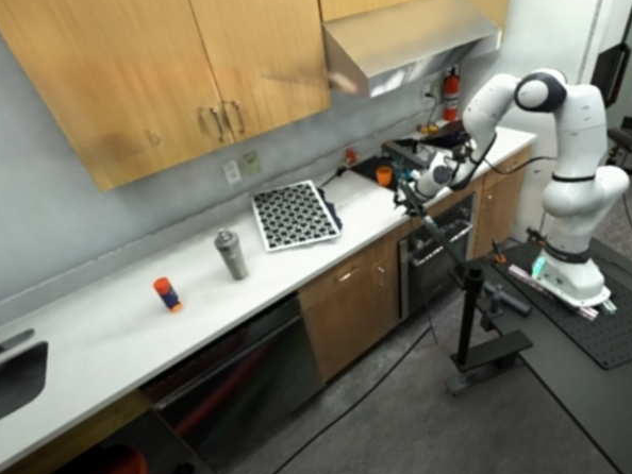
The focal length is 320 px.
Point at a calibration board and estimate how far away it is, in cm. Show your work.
Position in the image: (289, 222)
Endpoints: (258, 224), (326, 209)
Span in the image = sqrt((326 - 258)^2 + (224 - 209)^2) = 70 px
Physical span: about 32.4 cm
Depth = focal length * physical span / span in the image = 320 * 32.4 / 70 = 148.1 cm
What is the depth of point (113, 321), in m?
1.209
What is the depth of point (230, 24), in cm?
100.4
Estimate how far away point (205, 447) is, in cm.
130.4
